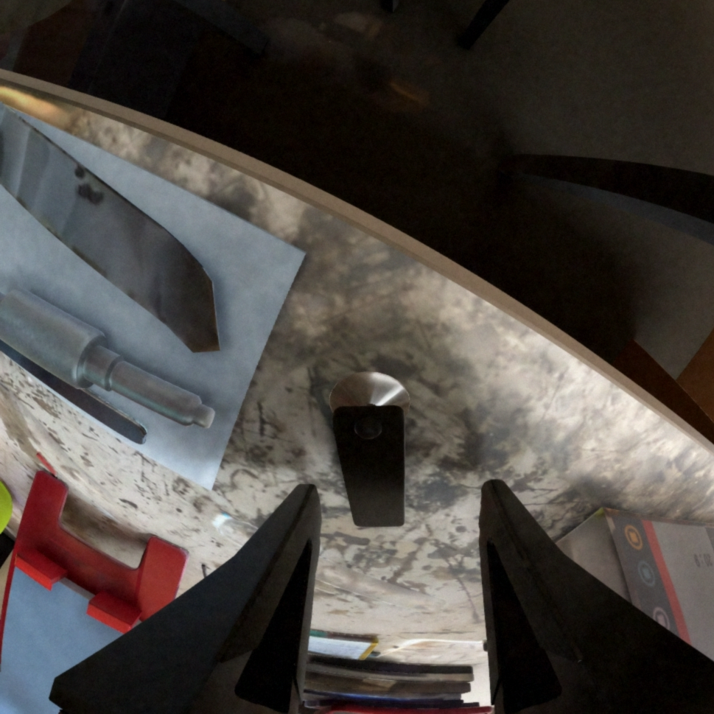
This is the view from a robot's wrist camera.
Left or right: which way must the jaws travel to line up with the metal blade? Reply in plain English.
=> With the gripper as reference, the metal blade sits to the left.
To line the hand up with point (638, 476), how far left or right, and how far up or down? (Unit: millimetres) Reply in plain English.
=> Aiming the tool tip at point (638, 476) without moving forward requires 92 mm to the right and 14 mm down.
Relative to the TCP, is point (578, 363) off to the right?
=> yes
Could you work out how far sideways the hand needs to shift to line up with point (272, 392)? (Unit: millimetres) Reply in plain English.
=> The left-right offset of point (272, 392) with respect to the end effector is 34 mm to the left.
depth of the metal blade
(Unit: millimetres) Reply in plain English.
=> Measured from the camera, the metal blade is 68 mm away.
